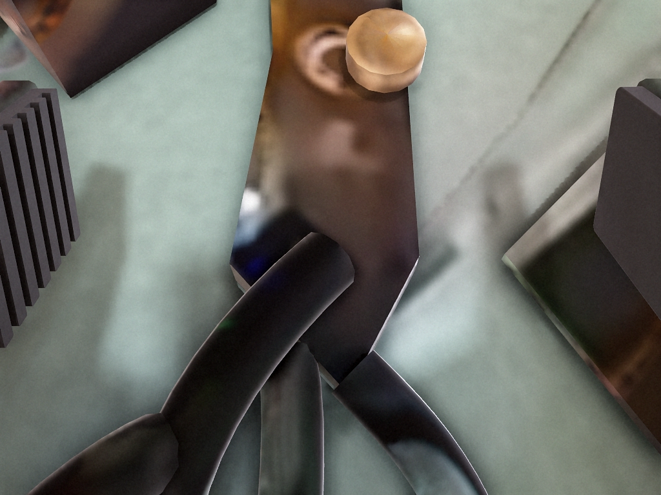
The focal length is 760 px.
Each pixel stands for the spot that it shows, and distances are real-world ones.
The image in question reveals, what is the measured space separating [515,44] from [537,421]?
8.2cm

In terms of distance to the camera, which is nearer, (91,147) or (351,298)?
(351,298)

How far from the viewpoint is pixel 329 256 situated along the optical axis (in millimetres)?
126

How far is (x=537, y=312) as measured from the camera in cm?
14.5

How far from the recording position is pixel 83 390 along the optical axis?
140mm

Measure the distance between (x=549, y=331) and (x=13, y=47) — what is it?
12.8cm

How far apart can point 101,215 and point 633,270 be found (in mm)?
103

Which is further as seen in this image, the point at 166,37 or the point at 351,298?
the point at 166,37

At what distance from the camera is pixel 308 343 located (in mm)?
130

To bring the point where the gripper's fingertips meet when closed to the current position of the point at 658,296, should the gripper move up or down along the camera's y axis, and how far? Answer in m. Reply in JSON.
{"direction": "down", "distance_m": 0.021}

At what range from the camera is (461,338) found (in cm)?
14.3

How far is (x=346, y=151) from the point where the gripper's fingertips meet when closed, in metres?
0.036

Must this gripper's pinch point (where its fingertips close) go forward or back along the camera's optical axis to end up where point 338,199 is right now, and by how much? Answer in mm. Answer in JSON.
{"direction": "forward", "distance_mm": 32}

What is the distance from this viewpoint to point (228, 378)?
0.372ft

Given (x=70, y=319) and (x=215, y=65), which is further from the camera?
(x=215, y=65)

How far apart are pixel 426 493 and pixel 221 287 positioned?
54 mm

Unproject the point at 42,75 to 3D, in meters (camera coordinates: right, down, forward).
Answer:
(-0.062, -0.037, 0.164)

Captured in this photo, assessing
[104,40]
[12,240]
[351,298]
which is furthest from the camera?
[104,40]

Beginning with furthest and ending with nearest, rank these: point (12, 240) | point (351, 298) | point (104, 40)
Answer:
point (104, 40) > point (351, 298) > point (12, 240)

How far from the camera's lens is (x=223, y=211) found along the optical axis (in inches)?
6.01

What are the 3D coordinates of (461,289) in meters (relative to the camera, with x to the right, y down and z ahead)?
(0.025, 0.008, 0.147)

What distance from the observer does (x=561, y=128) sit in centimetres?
15.9

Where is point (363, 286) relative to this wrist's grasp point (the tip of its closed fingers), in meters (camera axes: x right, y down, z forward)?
(0.005, 0.023, 0.026)

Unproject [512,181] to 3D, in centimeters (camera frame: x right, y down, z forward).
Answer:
(3.7, -1.3, 15.5)

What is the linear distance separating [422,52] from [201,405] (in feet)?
0.246

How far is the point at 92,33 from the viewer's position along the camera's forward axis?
0.151 meters
